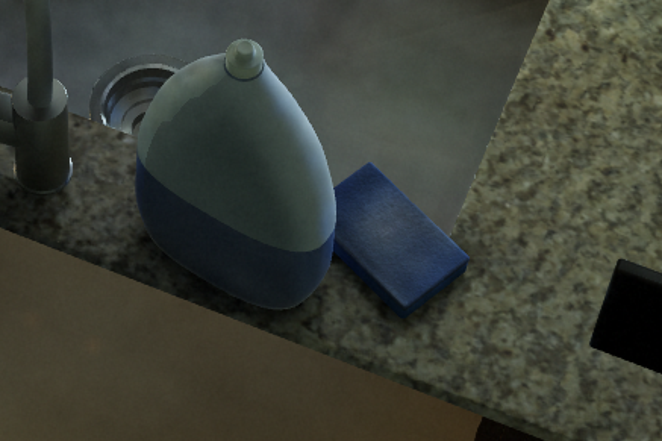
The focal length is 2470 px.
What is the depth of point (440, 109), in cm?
217.2
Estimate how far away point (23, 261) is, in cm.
275.8
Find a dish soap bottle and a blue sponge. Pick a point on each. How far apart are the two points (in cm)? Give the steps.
Dish soap bottle: pixel (218, 135), depth ~ 171.0 cm
Blue sponge: pixel (421, 261), depth ~ 186.8 cm
Offset across the image ~ 18.8 cm
Depth offset = 186.8 - 171.0 = 15.8 cm
Straight-line distance = sqrt(offset across the image**2 + depth offset**2) = sqrt(18.8**2 + 15.8**2) = 24.6 cm
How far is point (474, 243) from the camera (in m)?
1.902
